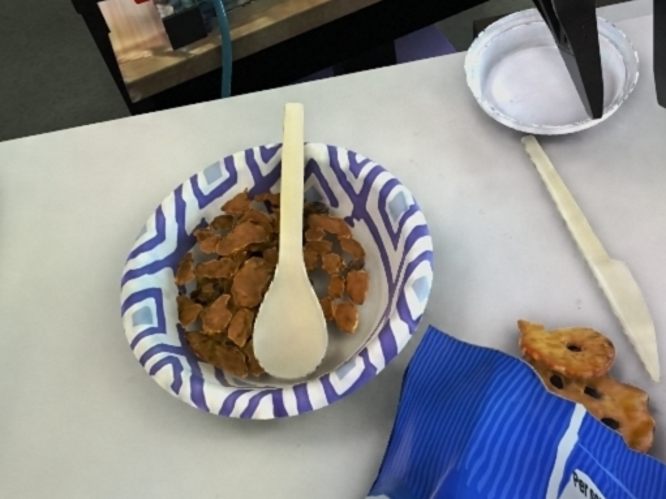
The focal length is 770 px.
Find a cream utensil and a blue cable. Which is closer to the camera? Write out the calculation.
Cream utensil: at (278, 327), depth ≈ 37.4 cm
Blue cable: at (220, 13), depth ≈ 69.9 cm
Comparison: 37.4 < 69.9
Answer: cream utensil
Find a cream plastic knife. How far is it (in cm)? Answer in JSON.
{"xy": [643, 339], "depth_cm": 34.9}
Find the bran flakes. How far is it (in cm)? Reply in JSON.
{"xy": [211, 344], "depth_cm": 37.5}
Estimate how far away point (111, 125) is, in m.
0.50
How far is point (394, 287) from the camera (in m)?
0.37
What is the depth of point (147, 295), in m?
0.38
